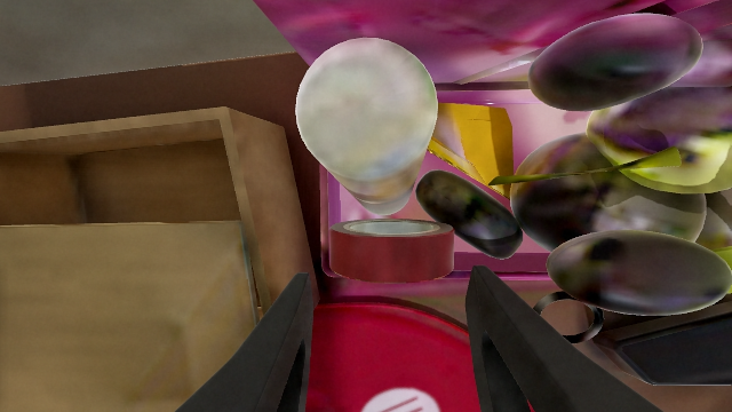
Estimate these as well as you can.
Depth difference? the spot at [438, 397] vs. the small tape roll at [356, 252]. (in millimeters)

42mm

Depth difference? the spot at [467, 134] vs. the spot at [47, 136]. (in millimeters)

27mm

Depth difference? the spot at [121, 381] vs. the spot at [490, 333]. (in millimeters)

23mm

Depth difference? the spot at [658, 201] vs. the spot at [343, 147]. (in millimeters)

48mm

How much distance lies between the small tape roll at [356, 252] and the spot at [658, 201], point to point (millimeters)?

78mm

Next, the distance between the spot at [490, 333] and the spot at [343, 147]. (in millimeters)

52mm

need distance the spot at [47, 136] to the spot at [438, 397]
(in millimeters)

149mm

